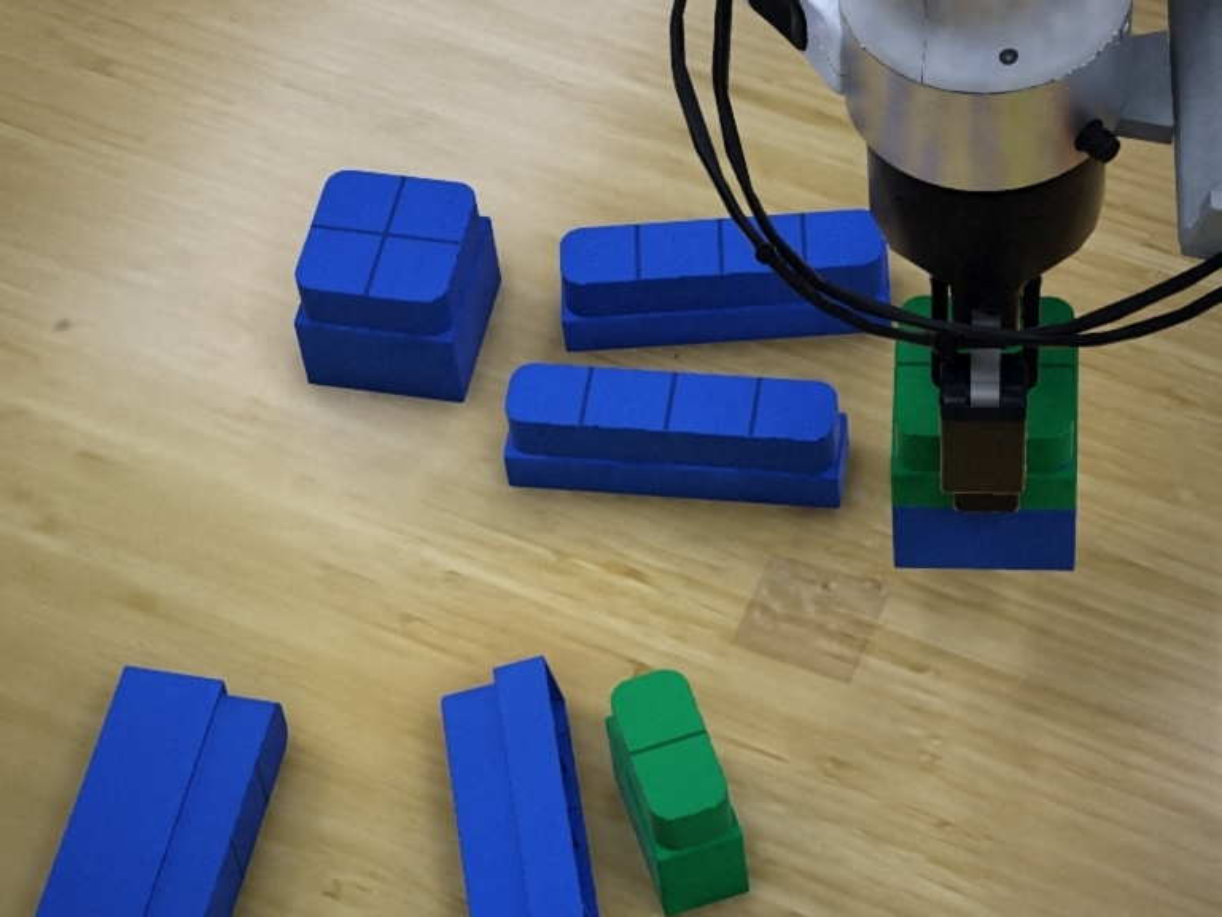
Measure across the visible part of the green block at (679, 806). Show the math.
Actual size: about 8.4 cm
Edges: (633, 678), (715, 902)
Apparent size = sqrt((715 - 633)^2 + (902 - 678)^2) = 239 px
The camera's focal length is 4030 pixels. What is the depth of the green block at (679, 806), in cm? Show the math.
Distance from the camera = focal length * actual size / apparent size = 4030 * 8.4 / 239 = 141.6 cm
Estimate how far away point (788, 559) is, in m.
1.49
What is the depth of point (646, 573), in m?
1.49
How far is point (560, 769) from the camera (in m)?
1.40
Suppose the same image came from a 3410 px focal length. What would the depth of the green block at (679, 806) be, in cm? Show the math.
Distance from the camera = focal length * actual size / apparent size = 3410 * 8.4 / 239 = 119.8 cm
